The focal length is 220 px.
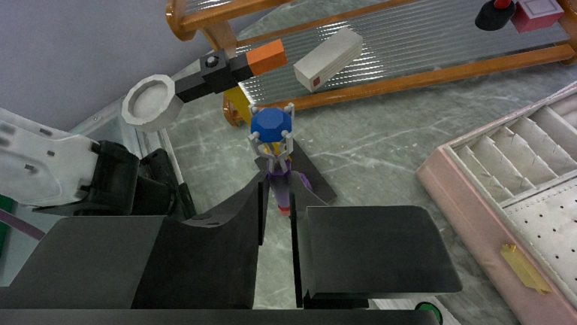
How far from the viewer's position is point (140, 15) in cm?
39.7

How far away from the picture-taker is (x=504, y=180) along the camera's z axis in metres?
0.21

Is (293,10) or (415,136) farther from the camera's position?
(293,10)

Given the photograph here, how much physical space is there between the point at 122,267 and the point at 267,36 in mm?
457

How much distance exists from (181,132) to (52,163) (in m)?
0.24

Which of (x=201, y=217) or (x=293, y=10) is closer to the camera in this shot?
(x=201, y=217)

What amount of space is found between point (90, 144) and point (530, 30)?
0.55 metres

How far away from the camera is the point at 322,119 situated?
1.142 ft

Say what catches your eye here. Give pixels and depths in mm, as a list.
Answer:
- small white carton (339, 44): 322 mm
- sapphire (261, 122): 91 mm
- pink jewelry box (460, 190): 210 mm

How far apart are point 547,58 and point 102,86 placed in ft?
2.42

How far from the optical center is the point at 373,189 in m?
0.29

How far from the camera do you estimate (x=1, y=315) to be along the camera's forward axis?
2.7cm

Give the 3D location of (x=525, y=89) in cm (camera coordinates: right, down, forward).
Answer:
(31.8, -9.8, 29.2)

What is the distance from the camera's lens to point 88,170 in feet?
0.68

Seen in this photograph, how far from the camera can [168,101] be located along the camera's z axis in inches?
6.52

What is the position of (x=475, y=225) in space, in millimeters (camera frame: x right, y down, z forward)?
(182, 61, 212)

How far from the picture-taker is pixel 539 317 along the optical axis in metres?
0.18

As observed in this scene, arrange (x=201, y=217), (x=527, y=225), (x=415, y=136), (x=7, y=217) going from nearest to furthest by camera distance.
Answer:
(x=201, y=217)
(x=7, y=217)
(x=527, y=225)
(x=415, y=136)
